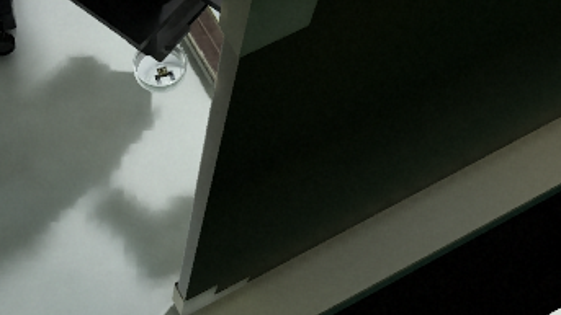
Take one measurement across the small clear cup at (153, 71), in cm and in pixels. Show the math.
Real span: about 3.8 cm
Edges: (134, 74), (186, 67)
Span in the image = sqrt((186 - 134)^2 + (74 - 67)^2) = 52 px
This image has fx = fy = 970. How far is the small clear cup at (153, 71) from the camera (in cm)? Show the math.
Distance = focal length * real span / span in the image = 970 * 3.8 / 52 = 70.9 cm
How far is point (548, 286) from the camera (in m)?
1.365
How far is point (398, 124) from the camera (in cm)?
43.2
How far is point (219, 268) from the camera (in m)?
0.520
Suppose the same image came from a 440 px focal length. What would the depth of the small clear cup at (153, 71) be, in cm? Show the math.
Distance = focal length * real span / span in the image = 440 * 3.8 / 52 = 32.2 cm
